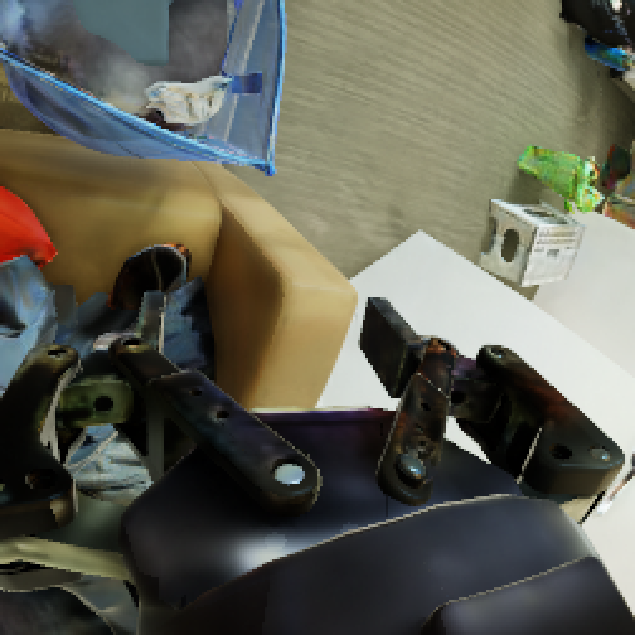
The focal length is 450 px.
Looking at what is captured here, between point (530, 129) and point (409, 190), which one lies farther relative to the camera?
point (530, 129)

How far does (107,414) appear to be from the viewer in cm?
10.6

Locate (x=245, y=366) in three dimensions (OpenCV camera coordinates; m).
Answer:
(-0.084, 0.059, 0.531)

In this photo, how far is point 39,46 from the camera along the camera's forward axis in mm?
393

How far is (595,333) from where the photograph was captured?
5.330 ft

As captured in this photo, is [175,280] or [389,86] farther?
[389,86]

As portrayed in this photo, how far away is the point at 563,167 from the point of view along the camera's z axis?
1322 millimetres

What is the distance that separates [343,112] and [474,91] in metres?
0.492

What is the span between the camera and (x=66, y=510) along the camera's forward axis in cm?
6.3

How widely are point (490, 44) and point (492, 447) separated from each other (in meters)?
1.470

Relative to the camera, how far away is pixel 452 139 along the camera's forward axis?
4.271ft

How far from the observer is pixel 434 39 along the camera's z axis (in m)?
1.103

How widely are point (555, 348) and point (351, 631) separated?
1.025m

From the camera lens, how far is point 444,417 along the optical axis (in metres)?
0.110

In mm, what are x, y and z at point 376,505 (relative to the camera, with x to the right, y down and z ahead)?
(12, 35, 80)

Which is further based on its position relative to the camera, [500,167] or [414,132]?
[500,167]

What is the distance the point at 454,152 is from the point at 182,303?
108.1 cm
